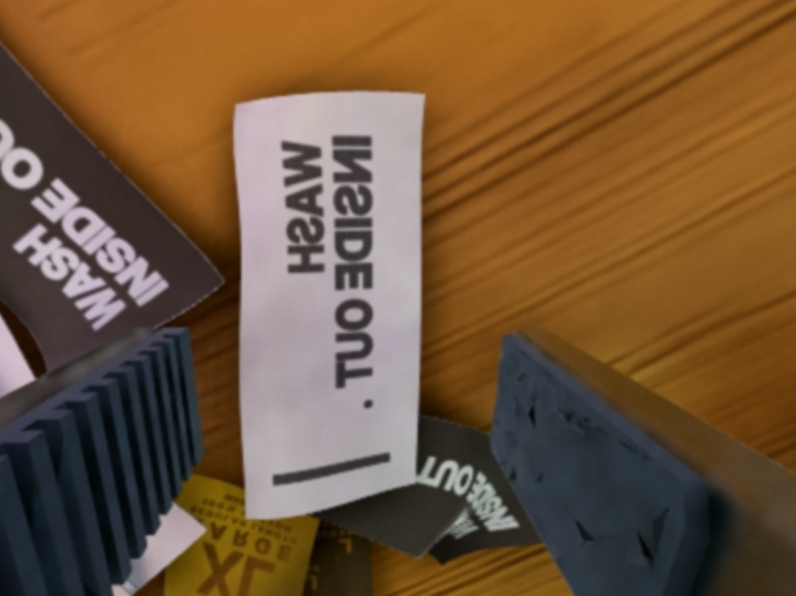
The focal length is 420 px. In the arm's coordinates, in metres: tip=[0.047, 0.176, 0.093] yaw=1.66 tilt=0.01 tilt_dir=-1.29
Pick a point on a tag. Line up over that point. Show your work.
Tag: at (322, 242)
Going straight down, the gripper lands at: (346, 358)
Error right in the image ~ -0.005 m
Error up in the image ~ 0.024 m
Image right, in the arm's axes = (cos(yaw), sin(yaw)) = (cos(1.66), sin(1.66)) = (-0.089, 0.996)
Image up, in the arm's axes = (-sin(yaw), cos(yaw)) = (-0.996, -0.089)
Move = error right * image right + error up * image up = -0.005 * (-0.089, 0.996) + 0.024 * (-0.996, -0.089) = (-0.023, -0.007) m
Target = tip + move = (0.047, 0.176) + (-0.023, -0.007) = (0.024, 0.169) m
Distance to move = sqrt((-0.023)**2 + (-0.007)**2) = 0.024 m
Already lined up (within 0.02 m)? 0.024 >= 0.02, so no
